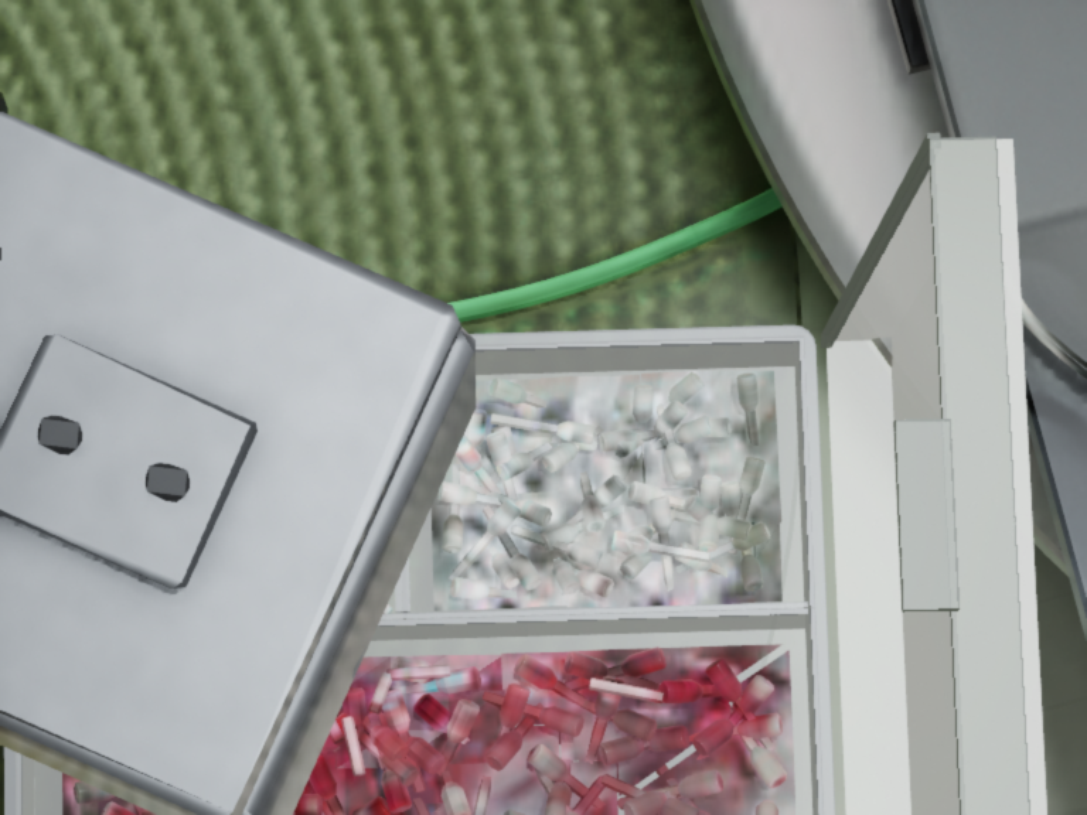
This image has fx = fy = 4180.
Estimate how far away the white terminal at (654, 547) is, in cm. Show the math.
Physical size ≈ 1.3 cm
Endpoints: (613, 539), (708, 558)
Size in pixels = √((708 − 613)² + (558 − 539)²) = 97 px
Distance = focal length × physical size ÷ size in pixels = 4180 × 1.3 ÷ 97 = 56.0 cm
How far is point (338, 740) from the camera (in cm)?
56.1
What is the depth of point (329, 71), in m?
0.60
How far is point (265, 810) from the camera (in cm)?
28.7
